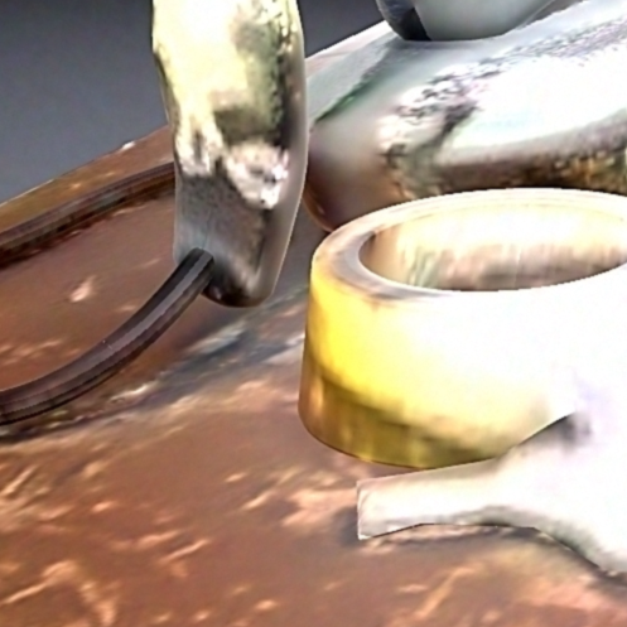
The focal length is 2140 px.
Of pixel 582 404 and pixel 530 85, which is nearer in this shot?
pixel 582 404

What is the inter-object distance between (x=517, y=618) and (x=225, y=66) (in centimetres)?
15.7

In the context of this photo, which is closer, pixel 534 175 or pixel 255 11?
pixel 255 11

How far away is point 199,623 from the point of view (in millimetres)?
376

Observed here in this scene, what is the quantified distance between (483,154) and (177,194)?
80mm

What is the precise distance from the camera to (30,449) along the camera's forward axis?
1.497 feet

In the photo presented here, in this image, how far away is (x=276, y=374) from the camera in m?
0.486

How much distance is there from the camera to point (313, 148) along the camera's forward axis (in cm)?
53.5

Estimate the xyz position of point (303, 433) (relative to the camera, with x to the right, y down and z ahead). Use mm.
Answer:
(-2, 25, 453)

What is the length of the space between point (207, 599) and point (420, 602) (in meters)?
0.039

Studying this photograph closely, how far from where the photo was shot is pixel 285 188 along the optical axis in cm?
48.1

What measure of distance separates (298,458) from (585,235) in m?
0.084

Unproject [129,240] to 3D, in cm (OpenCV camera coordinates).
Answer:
(-5.1, -2.0, 59.2)

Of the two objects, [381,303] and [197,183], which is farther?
[197,183]

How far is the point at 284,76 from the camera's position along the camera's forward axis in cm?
47.6

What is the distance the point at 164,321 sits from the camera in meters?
0.473

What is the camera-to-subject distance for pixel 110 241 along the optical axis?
23.31 inches
